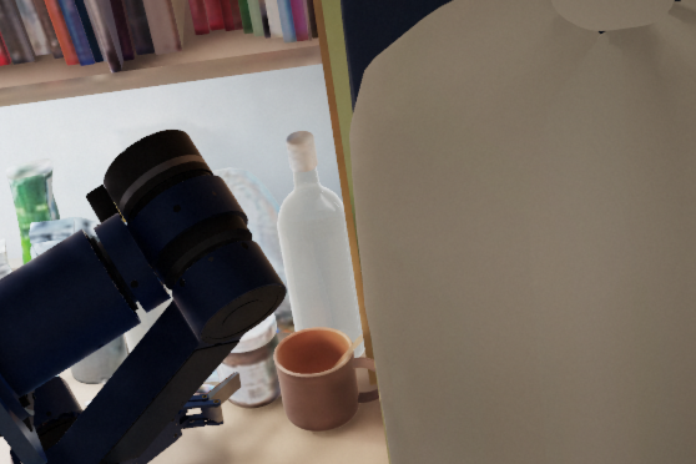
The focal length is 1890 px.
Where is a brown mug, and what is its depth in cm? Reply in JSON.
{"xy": [319, 388], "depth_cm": 222.6}
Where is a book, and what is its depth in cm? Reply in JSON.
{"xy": [201, 16], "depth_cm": 210.8}
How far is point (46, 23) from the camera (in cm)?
209.6
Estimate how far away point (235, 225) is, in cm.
155.7
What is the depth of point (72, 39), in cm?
208.0
